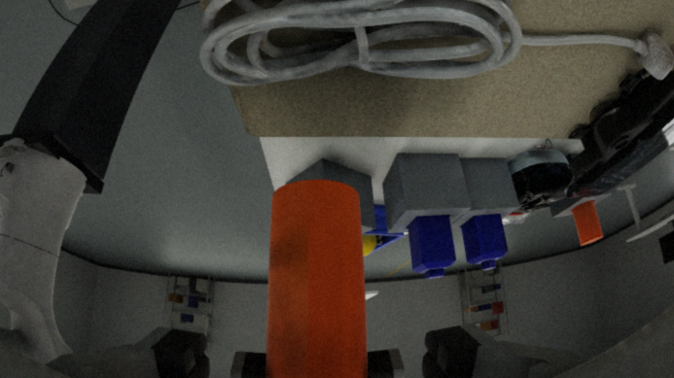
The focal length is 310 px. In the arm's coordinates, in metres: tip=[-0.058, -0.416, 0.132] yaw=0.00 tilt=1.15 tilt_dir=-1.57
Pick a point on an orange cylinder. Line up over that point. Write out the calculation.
Orange cylinder: at (309, 302)
Spot straight below the gripper: (311, 5)
Offset right in the image ≈ -0.002 m
Offset up in the image ≈ -0.029 m
Image right, in the arm's axes = (cos(yaw), sin(yaw)) = (cos(0.00), sin(0.00)) = (1.000, 0.000)
Image up, in the arm's axes = (-sin(yaw), cos(yaw)) = (0.000, 1.000)
Move = offset right * image right + offset up * image up = -0.002 * (1.000, 0.000) + (-0.029) * (0.000, 1.000) = (-0.002, -0.029) m
Target = tip + move = (-0.058, -0.416) + (-0.002, -0.029) = (-0.060, -0.445) m
Distance to move = sqrt((-0.002)^2 + (-0.029)^2) = 0.029 m
Lined up to begin with (within 0.02 m)? 0.029 >= 0.02, so no
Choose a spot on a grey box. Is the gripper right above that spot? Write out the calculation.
Grey box: at (406, 188)
Spot straight below the gripper: (311, 5)
Offset right in the image ≈ 0.109 m
Offset up in the image ≈ -0.232 m
Image right, in the arm's axes = (cos(yaw), sin(yaw)) = (cos(0.00), sin(0.00)) = (1.000, 0.000)
Image up, in the arm's axes = (-sin(yaw), cos(yaw)) = (0.000, 1.000)
Move = offset right * image right + offset up * image up = 0.109 * (1.000, 0.000) + (-0.232) * (0.000, 1.000) = (0.109, -0.232) m
Target = tip + move = (-0.058, -0.416) + (0.109, -0.232) = (0.051, -0.648) m
Distance to move = sqrt(0.109^2 + (-0.232)^2) = 0.256 m
Lined up (within 0.02 m)? 0.256 >= 0.02, so no
